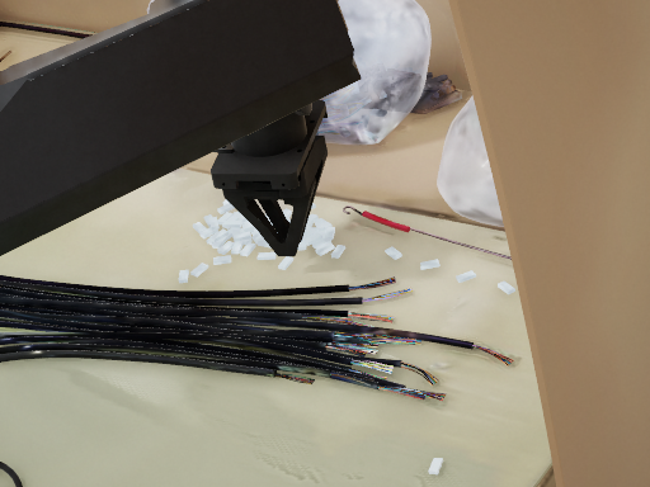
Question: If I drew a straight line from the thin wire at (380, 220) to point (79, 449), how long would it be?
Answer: 1 foot

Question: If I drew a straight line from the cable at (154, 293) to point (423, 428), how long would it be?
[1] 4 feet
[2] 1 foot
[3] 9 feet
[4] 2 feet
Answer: [2] 1 foot

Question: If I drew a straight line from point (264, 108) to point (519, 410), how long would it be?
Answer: 1 foot

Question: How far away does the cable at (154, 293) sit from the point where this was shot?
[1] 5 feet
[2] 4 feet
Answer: [1] 5 feet

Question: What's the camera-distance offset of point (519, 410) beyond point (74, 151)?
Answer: 1 foot

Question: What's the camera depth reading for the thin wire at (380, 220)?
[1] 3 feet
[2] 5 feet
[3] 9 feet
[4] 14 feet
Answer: [2] 5 feet

